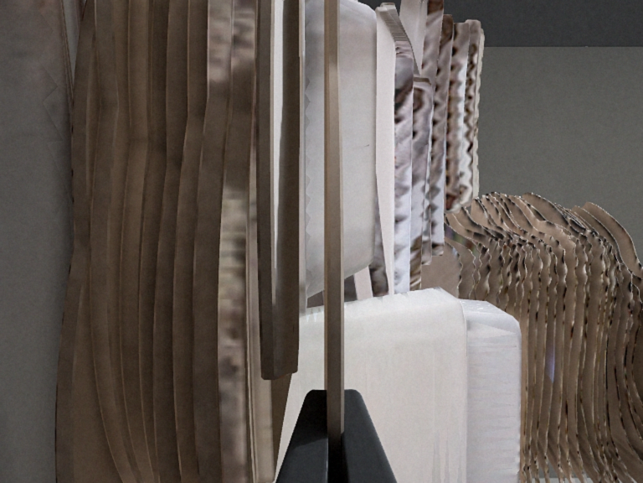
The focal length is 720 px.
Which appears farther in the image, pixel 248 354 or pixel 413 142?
pixel 413 142

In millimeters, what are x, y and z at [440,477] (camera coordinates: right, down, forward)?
(75, 149, 456)

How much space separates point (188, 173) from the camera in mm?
157

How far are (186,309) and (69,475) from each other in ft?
0.143

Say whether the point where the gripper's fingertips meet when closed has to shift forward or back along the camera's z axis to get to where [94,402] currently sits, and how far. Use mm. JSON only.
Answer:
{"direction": "forward", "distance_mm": 37}

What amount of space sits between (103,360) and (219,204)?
5.1 centimetres

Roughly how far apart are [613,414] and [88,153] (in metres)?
0.601

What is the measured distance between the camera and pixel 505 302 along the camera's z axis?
1.940 feet

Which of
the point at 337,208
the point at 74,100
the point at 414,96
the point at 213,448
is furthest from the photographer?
the point at 414,96

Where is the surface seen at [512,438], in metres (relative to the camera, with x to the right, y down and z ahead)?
(0.122, 0.125, 0.458)

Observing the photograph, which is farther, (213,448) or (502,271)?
(502,271)

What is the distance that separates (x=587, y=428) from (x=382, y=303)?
0.262 meters

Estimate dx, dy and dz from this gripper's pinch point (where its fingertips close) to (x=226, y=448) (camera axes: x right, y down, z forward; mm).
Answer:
(-20, 9, 8)

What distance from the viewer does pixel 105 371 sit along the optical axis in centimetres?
16.5

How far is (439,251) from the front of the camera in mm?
603

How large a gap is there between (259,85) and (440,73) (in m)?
0.465

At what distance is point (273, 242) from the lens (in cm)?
10.7

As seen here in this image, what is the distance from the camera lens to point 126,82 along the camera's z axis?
0.584 ft

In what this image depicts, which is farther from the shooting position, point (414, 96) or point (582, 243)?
point (582, 243)

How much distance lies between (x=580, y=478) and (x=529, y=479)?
52 mm

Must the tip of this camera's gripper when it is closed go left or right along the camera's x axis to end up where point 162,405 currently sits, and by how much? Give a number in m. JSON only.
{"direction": "left", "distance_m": 0.036}

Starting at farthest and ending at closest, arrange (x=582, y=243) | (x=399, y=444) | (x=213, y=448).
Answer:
(x=582, y=243) > (x=399, y=444) > (x=213, y=448)

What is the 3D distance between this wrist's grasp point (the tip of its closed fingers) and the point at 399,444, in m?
0.346

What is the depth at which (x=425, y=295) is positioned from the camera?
1.681 feet

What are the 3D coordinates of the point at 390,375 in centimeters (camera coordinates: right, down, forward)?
(4.4, 8.4, 45.4)

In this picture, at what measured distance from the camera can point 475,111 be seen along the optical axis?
23.66 inches

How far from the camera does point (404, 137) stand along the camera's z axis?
50.2 cm
